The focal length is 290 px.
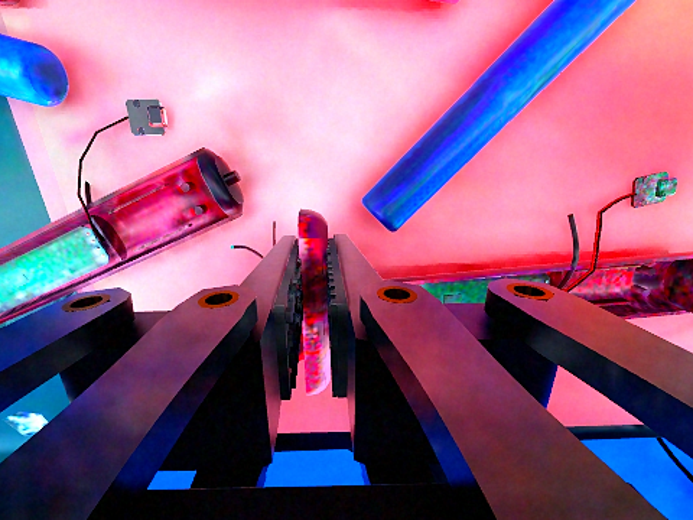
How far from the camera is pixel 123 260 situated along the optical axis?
0.15 m

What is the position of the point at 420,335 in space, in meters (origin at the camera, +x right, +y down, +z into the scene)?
(0.008, 0.009, 0.034)

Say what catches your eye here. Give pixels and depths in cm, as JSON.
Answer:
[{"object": "blue battery", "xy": [579, 25], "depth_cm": 12.5}, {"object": "small circuit board", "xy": [656, 182], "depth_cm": 17.3}]

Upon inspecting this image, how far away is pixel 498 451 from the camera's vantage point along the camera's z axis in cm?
2.1

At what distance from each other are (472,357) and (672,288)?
0.23 metres

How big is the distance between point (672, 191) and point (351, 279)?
20.7 centimetres

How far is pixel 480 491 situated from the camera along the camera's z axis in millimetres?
19

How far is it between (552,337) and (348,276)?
0.04 meters

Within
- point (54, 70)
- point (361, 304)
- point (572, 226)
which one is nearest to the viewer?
point (361, 304)

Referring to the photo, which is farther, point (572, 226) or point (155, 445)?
point (572, 226)

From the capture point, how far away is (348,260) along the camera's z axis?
7.5 centimetres

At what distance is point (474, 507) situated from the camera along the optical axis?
1.9 cm

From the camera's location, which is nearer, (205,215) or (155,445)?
(155,445)

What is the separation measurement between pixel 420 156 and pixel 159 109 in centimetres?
12.8

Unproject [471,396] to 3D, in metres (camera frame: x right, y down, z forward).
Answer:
(0.010, 0.012, 0.026)

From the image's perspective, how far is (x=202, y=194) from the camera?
0.488 feet

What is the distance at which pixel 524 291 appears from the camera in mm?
49

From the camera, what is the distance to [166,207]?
149 mm
